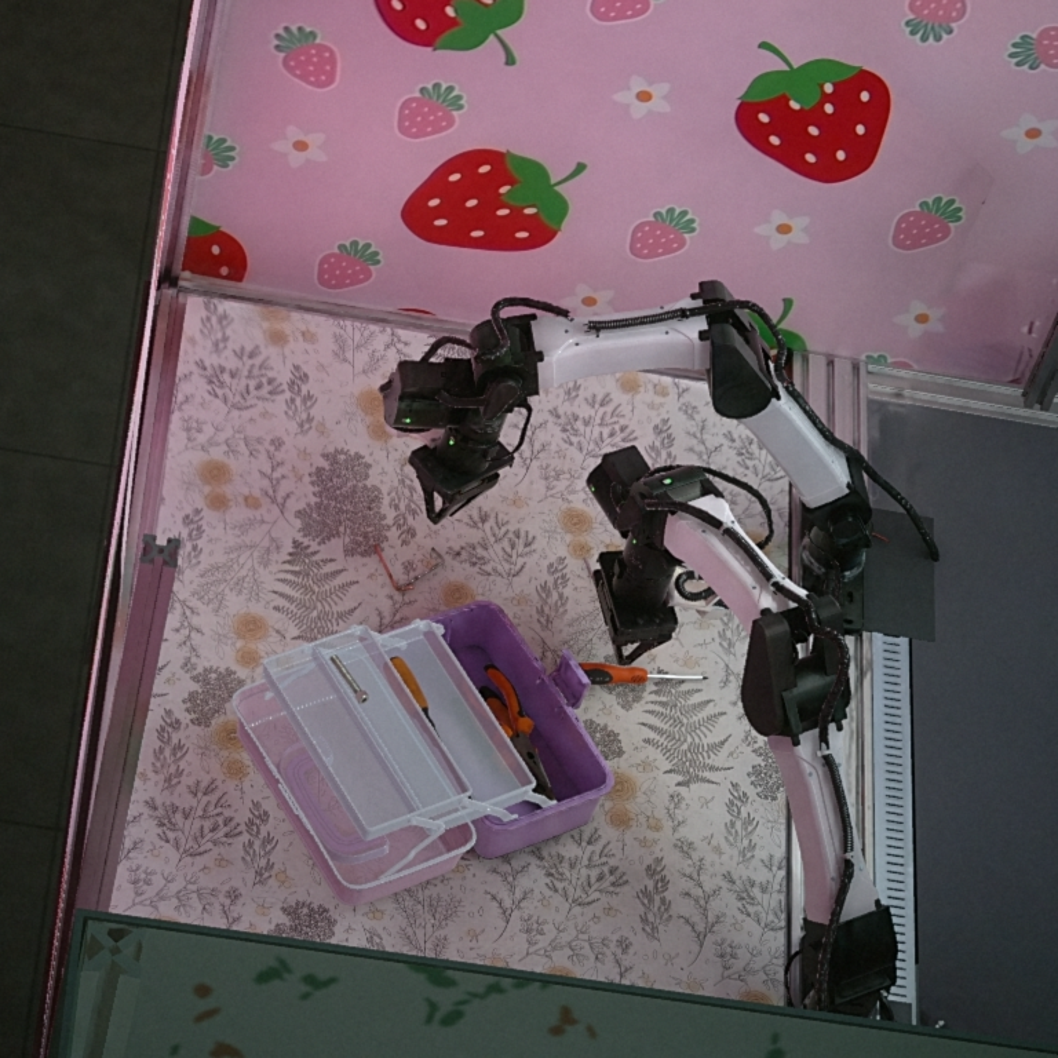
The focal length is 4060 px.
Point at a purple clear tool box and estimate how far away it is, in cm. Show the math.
Location: (401, 794)
Endpoints: (272, 794), (590, 684)
Apparent size = √((590 − 272)² + (794 − 684)²) = 336 px
True size ≈ 36.0 cm
Distance from the camera = focal length × true size / apparent size = 4060 × 36.0 / 336 = 435.0 cm
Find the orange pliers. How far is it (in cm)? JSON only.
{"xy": [511, 699], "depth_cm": 426.8}
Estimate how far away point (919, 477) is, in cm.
461.2
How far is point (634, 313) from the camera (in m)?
4.175
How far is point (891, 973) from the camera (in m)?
4.056
